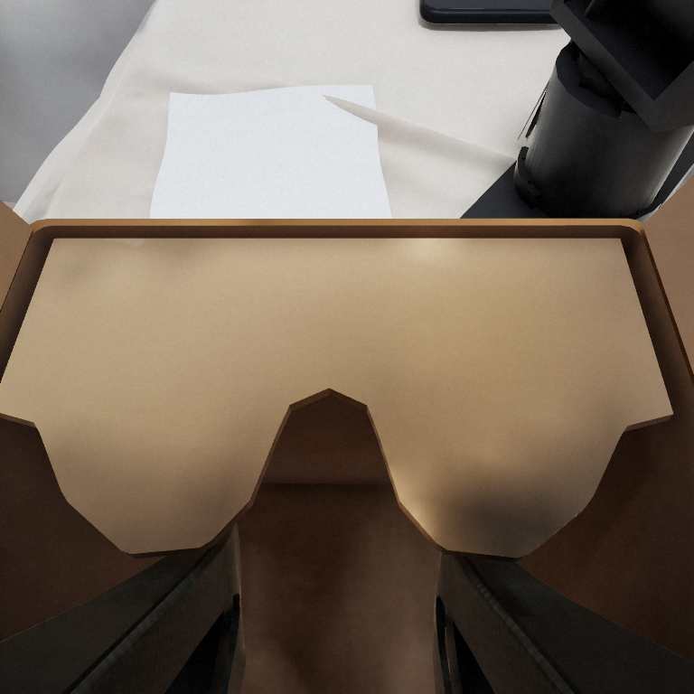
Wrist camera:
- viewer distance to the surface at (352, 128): 32 cm
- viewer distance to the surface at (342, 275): 10 cm
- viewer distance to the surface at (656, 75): 21 cm
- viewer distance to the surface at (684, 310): 9 cm
